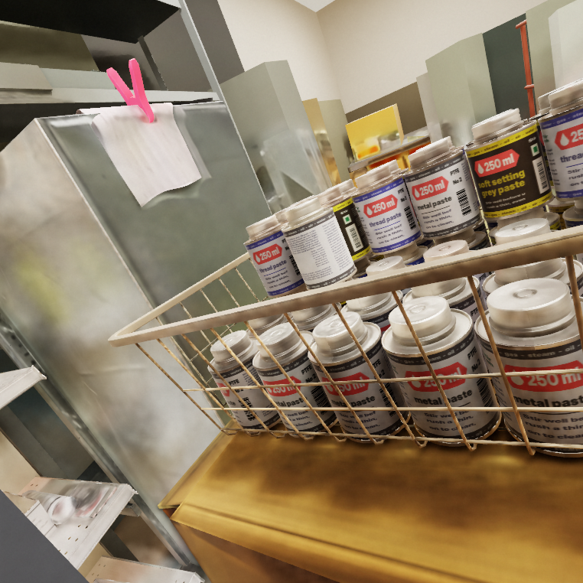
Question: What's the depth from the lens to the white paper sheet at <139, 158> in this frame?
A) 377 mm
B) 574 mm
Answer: B) 574 mm

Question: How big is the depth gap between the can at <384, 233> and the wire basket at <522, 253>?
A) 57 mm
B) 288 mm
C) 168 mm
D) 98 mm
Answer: B) 288 mm

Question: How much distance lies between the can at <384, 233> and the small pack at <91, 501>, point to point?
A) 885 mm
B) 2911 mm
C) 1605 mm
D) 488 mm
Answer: A) 885 mm

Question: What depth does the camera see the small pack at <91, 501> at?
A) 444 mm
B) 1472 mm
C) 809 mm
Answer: C) 809 mm

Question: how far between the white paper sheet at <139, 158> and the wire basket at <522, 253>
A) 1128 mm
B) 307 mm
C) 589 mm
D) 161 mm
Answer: C) 589 mm

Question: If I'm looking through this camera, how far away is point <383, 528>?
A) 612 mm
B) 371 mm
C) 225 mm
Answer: C) 225 mm

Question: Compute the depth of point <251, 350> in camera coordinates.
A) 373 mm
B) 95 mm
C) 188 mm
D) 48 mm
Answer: A) 373 mm

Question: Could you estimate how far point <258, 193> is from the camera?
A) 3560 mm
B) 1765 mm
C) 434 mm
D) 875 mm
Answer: D) 875 mm

